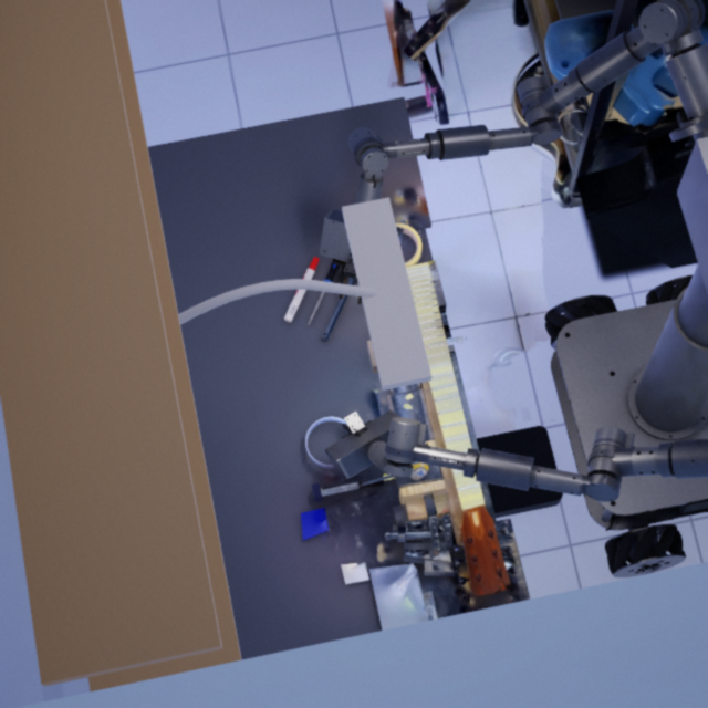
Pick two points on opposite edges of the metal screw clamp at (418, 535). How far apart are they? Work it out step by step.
Actual span ≈ 8.1 cm
Edges: (418, 520), (419, 562)
Span in pixels = √((419 − 418)² + (562 − 520)²) = 42 px
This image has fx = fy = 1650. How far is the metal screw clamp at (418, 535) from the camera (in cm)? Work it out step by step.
Depth = focal length × actual span ÷ span in pixels = 1650 × 8.1 ÷ 42 = 318.2 cm
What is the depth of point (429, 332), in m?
3.227
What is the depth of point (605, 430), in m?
2.922
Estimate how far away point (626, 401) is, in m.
3.850
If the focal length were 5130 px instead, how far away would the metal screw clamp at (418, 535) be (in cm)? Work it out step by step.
Depth = focal length × actual span ÷ span in pixels = 5130 × 8.1 ÷ 42 = 989.4 cm
